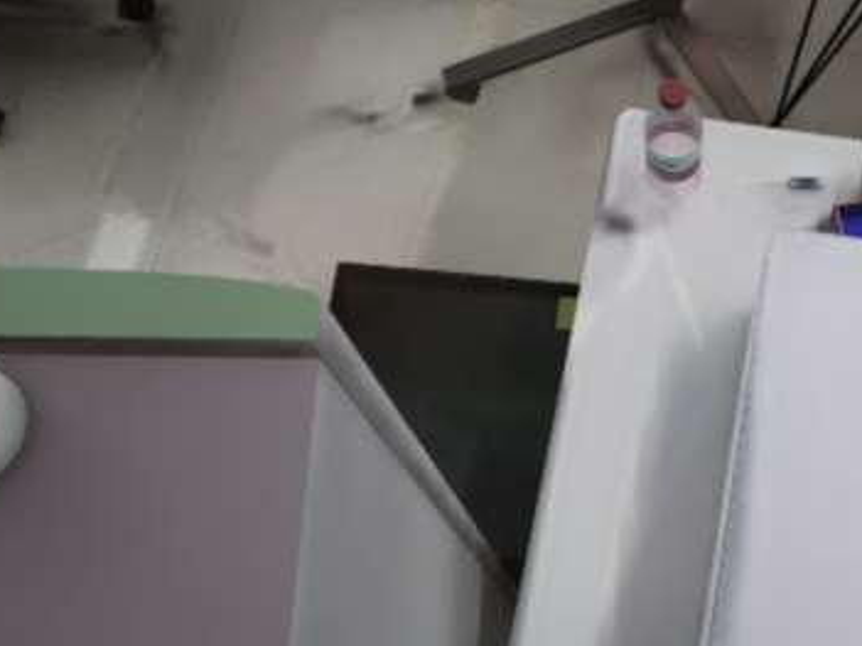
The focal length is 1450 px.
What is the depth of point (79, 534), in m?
0.940
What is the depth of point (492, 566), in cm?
187.4
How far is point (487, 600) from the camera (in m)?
1.827
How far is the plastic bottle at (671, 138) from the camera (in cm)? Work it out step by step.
True span ≈ 6.3 cm
Edges: (646, 138), (701, 138)
Apparent span = 701 - 646 = 55 px
Distance = focal length * true span / apparent span = 1450 * 6.3 / 55 = 166.1 cm
